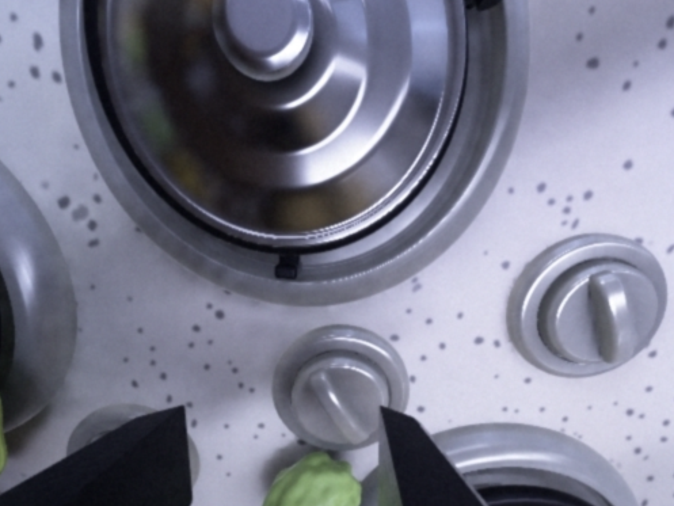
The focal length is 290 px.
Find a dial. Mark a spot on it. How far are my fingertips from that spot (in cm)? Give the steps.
Where the fingertips would meet: pixel (283, 453), depth ≈ 6.9 cm
Dial: pixel (582, 316), depth ≈ 9.8 cm
Forward = object depth − fingertip depth = 9.8 − 6.9 = 2.9 cm
Right of the fingertips ≈ 9.4 cm
Down from the fingertips ≈ -3.0 cm
Total distance = √(forward² + right² + down²) = √(2.9² + 9.4² + (-3.0)²) = 10.3 cm
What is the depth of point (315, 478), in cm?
10.6
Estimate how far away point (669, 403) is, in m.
0.119
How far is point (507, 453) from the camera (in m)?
0.113
